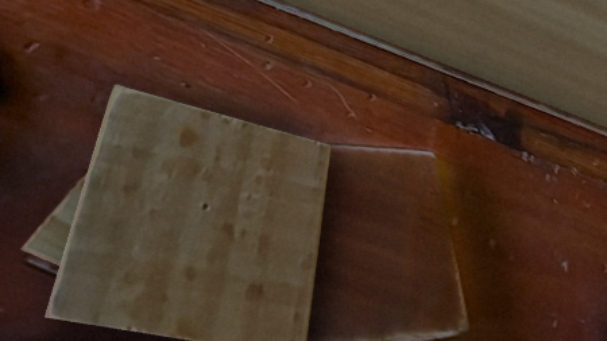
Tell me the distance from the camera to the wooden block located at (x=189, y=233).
74 mm.

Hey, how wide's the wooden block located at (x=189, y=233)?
55 mm.

